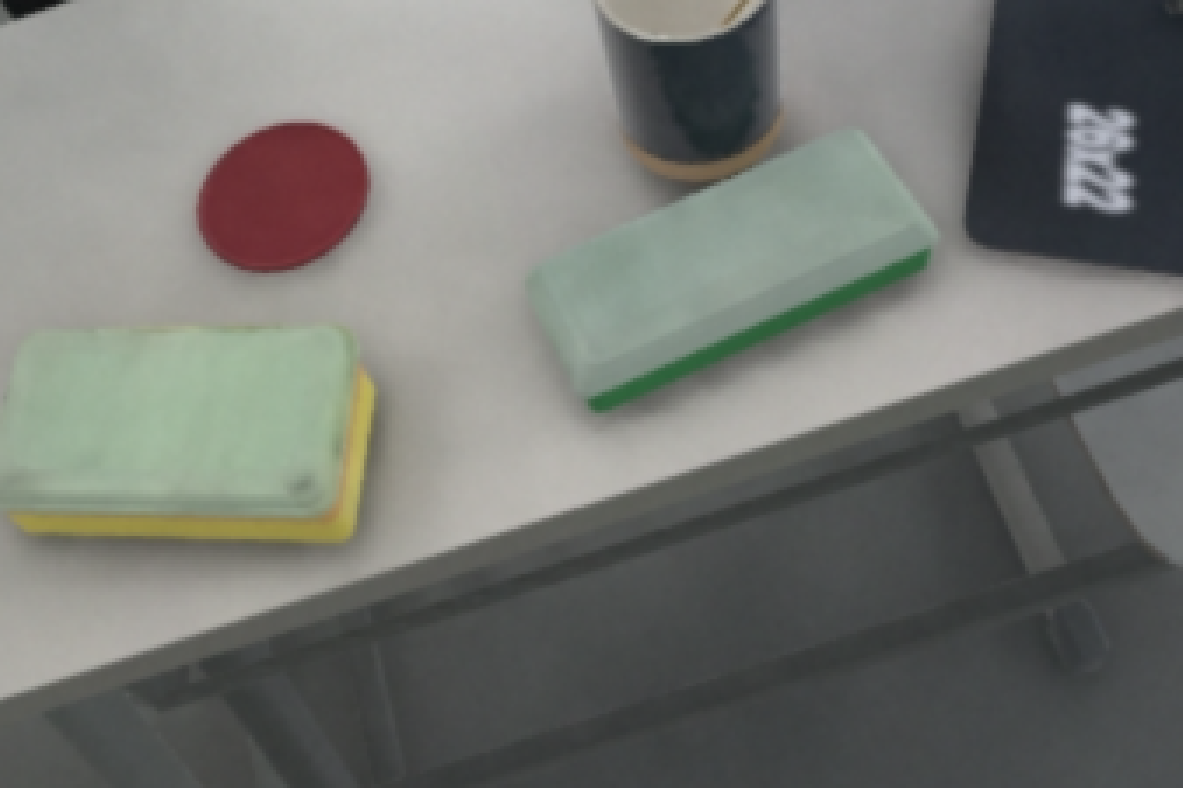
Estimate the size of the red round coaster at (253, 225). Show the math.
Actual size ≈ 8.9 cm
Opposite edges: (203, 237), (363, 156)
Size in pixels = √((363 - 203)² + (237 - 156)²) = 179 px
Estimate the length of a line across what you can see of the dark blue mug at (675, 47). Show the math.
Actual size ≈ 7.5 cm
Opposite edges: (605, 64), (780, 22)
Size in pixels = √((780 - 605)² + (64 - 22)²) = 180 px
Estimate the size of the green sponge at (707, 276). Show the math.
Actual size ≈ 16.1 cm
Opposite edges: (553, 345), (905, 188)
Size in pixels = √((905 - 553)² + (345 - 188)²) = 385 px
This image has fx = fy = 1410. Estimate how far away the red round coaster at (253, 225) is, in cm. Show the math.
Depth = focal length × actual size / size in pixels = 1410 × 8.9 / 179 = 70.1 cm
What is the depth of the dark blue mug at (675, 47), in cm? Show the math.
Depth = focal length × actual size / size in pixels = 1410 × 7.5 / 180 = 58.8 cm
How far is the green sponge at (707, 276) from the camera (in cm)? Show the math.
Depth = focal length × actual size / size in pixels = 1410 × 16.1 / 385 = 59.0 cm
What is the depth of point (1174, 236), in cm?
57.9
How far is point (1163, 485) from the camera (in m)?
0.87
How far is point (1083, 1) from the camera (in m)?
0.65
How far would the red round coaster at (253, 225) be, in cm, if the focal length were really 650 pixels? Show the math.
Depth = focal length × actual size / size in pixels = 650 × 8.9 / 179 = 32.3 cm
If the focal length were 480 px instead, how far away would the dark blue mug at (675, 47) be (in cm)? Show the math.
Depth = focal length × actual size / size in pixels = 480 × 7.5 / 180 = 20.0 cm
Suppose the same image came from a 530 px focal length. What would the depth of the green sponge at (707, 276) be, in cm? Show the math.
Depth = focal length × actual size / size in pixels = 530 × 16.1 / 385 = 22.2 cm
